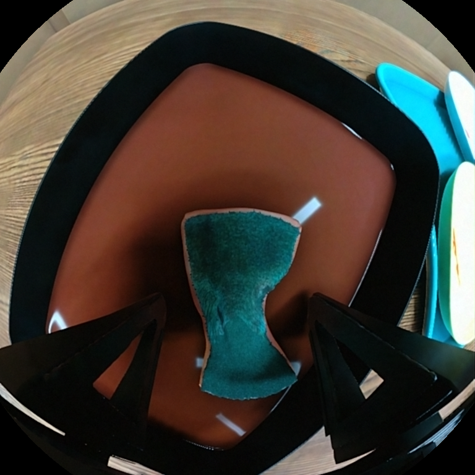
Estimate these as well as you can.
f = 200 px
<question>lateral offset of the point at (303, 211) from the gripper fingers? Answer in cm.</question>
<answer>right by 3.5 cm</answer>
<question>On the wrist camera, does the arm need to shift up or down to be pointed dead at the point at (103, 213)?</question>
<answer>up</answer>
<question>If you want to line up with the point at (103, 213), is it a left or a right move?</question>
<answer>left</answer>
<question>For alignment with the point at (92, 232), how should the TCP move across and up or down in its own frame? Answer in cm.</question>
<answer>left by 8.6 cm and up by 3.0 cm</answer>
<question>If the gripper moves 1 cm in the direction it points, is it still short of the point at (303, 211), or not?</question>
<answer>yes</answer>
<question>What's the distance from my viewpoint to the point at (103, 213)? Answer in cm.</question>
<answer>9.8 cm</answer>
